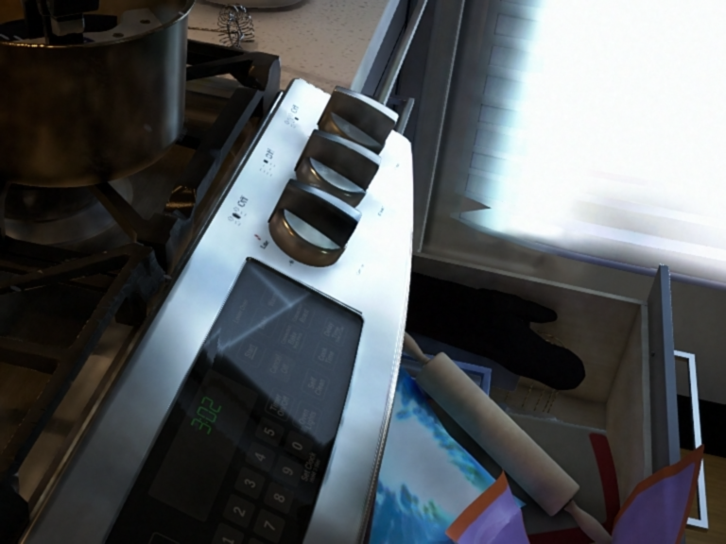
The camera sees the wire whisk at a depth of 3 feet.
